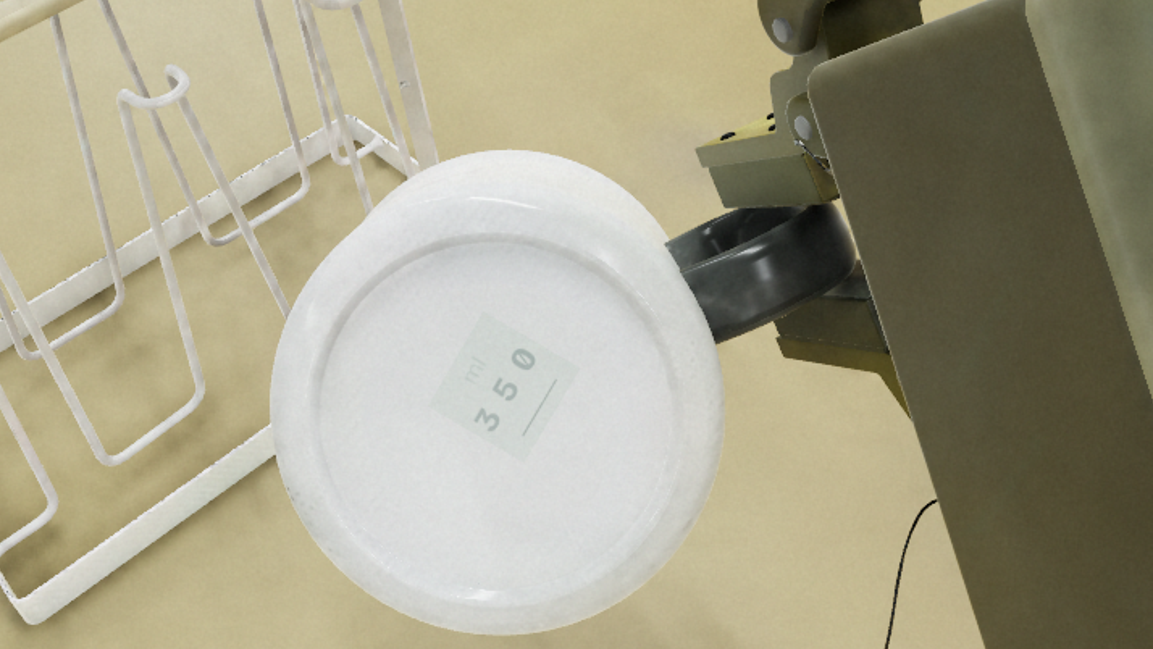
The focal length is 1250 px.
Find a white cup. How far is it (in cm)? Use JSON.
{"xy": [491, 288], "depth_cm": 23.5}
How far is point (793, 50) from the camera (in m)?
0.22
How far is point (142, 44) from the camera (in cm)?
69.1
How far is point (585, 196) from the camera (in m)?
0.25
